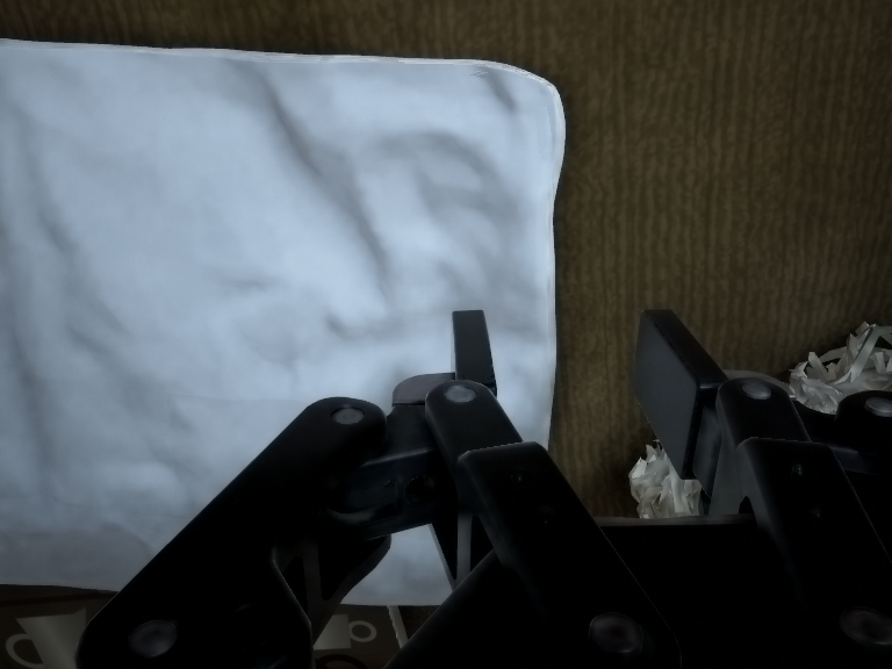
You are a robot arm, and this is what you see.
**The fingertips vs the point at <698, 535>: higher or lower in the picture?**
In the picture, the fingertips appear higher than the point at <698, 535>.

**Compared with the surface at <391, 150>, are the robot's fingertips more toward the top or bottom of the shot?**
The robot's fingertips are closer to the bottom edge than the surface at <391, 150>.

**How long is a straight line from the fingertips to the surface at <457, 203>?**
Close to 4.7cm.

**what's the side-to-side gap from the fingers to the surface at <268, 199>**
I'd say 7.1cm left.

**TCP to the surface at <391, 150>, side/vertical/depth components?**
I'd say 3.9cm left, 4.0cm up and 3.1cm forward.

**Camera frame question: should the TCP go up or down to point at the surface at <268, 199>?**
Camera frame says up.

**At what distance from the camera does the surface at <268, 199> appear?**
I'd say 18.9cm.

